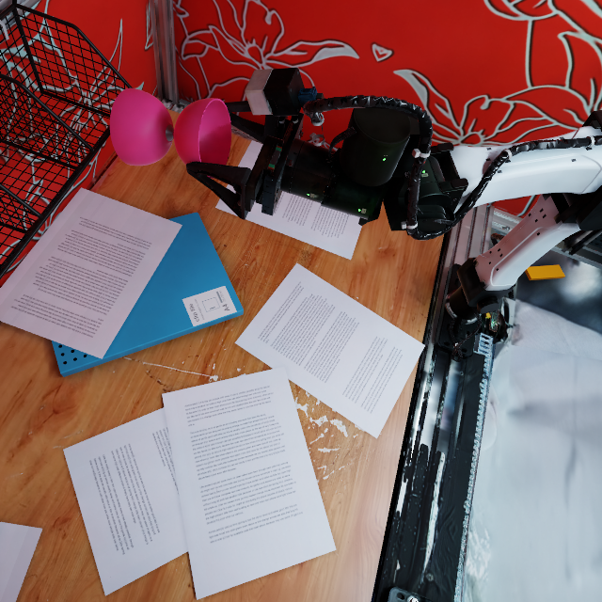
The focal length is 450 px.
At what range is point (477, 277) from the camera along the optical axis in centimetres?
77.9

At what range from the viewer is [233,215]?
3.051 feet

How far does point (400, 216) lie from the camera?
48.8cm

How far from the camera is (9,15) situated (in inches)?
21.16

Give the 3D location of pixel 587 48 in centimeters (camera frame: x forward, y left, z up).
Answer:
(74.4, -46.9, 41.3)

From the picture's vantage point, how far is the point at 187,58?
1.00m

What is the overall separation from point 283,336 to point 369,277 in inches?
8.90

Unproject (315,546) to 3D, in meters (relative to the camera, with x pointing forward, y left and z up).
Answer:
(0.686, -0.022, -0.370)

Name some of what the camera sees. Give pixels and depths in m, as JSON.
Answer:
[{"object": "pink toy", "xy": [205, 138], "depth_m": 0.538}, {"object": "blue folder", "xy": [177, 295], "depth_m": 0.807}, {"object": "white paper sheet", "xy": [285, 335], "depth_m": 0.831}, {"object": "yellow block", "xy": [536, 274], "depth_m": 1.005}, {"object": "black wire basket", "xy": [90, 154], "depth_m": 0.542}]

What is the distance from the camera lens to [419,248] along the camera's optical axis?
3.224ft

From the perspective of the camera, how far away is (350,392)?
0.81m

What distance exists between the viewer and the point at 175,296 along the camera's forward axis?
80.6 cm

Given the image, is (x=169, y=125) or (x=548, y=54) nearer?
(x=169, y=125)

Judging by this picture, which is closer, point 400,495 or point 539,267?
point 400,495

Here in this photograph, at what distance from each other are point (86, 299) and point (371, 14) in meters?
0.70

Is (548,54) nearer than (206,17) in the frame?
Yes

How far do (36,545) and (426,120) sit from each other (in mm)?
718

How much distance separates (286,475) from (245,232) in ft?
1.53
